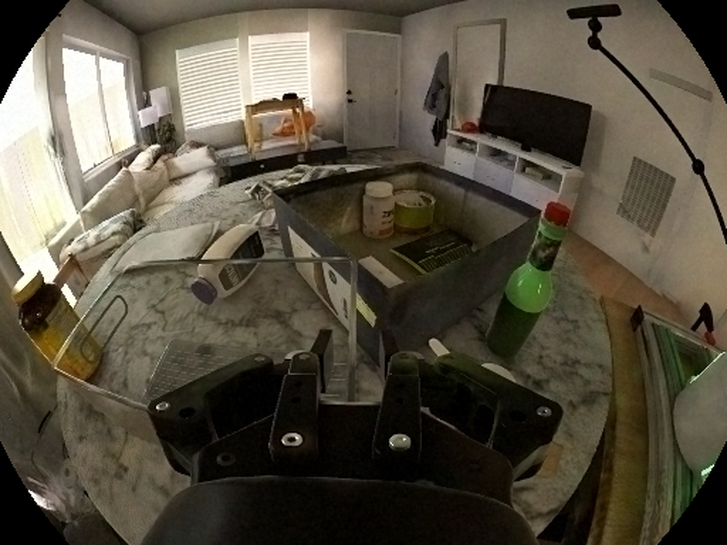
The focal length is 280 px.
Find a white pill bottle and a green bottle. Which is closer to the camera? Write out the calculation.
White pill bottle: at (376, 210), depth: about 45.6 cm
Green bottle: at (506, 328), depth: about 26.1 cm
Compare the depths: 26.1 < 45.6
Closer: green bottle
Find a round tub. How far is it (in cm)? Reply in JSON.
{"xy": [418, 209], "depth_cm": 46.5}
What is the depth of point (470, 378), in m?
0.091
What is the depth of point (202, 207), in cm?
64.7
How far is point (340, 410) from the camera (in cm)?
7.8
